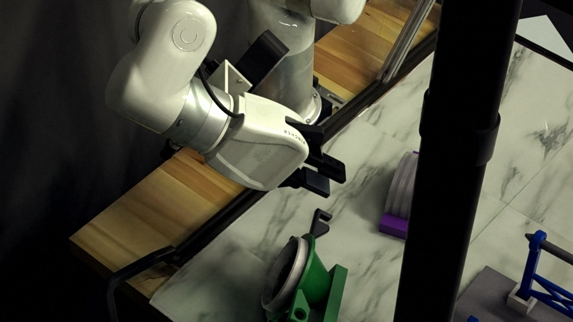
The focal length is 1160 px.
Q: how far away is the hopper at x=294, y=267 from the camera in this shot
A: It's roughly 5 feet from the lens.
Q: When you look at this photo, can you tell me which of the two, the grey rod at x=558, y=251 or the spot at pixel x=123, y=177, is positioned farther away from the camera that took it?
A: Probably the spot at pixel x=123, y=177.
Q: Who's closer to the camera, the spot at pixel x=108, y=165 or the trestle at x=535, y=252?
A: The trestle at x=535, y=252, by the look of it.
Q: Estimate the camera's range to the spot at pixel x=242, y=18.
A: Close to 7 feet.
Q: What is the depth value of the spot at pixel x=136, y=38?
A: Depth: 4 feet.
